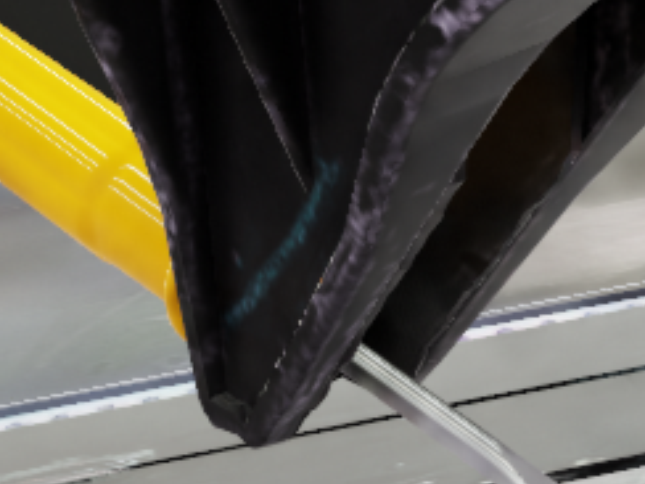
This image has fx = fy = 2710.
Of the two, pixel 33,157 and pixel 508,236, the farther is pixel 33,157.
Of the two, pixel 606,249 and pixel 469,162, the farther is pixel 606,249.
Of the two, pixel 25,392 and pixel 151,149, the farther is pixel 25,392.
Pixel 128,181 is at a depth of 31.9 cm.
